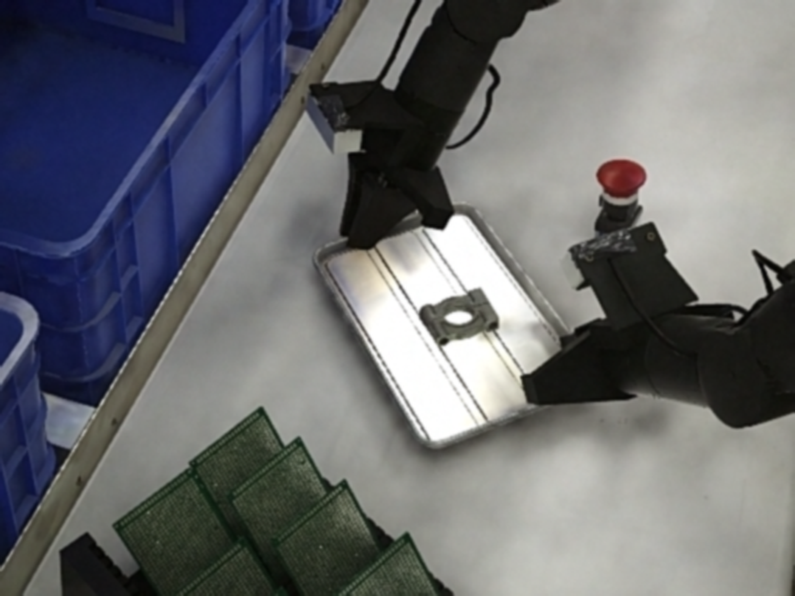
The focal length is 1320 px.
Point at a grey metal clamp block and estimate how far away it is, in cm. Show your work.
Location: (475, 308)
Edge pixels: (427, 328), (491, 307)
Size in the image = √((491 - 427)² + (328 - 307)²) = 67 px
Real size ≈ 5.2 cm
Depth = focal length · real size / size in the image = 1320 · 5.2 / 67 = 102.4 cm
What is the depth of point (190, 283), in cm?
107.0
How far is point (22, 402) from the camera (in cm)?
82.9
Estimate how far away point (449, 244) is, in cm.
108.4
